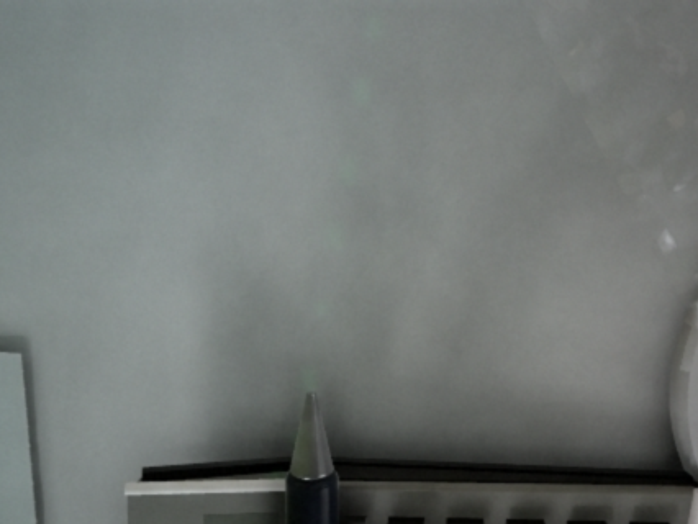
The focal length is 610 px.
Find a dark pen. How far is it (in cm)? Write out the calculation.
Location: (312, 469)
Endpoints: (285, 510), (339, 510)
Apparent size = 339 − 285 = 54 px
True size ≈ 1.2 cm
Depth = focal length × true size ÷ apparent size = 610 × 1.2 ÷ 54 = 13.6 cm
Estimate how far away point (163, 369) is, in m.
0.170
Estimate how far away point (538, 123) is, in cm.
14.0
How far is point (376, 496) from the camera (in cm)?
14.9
